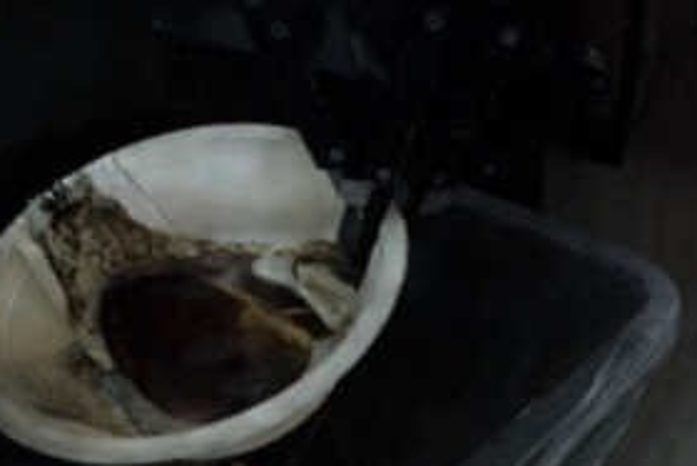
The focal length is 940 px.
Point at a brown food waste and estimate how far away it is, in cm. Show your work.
Pixel: (135, 260)
Endpoints: (15, 241), (310, 349)
Size in pixels = sqrt((310 - 15)**2 + (349 - 241)**2) = 314 px
Actual size ~ 11.3 cm
Distance = focal length * actual size / size in pixels = 940 * 11.3 / 314 = 33.8 cm
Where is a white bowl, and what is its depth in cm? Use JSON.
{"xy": [46, 377], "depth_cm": 33.0}
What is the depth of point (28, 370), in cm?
32.4
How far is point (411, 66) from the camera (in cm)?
28.6
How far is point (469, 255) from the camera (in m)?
0.56
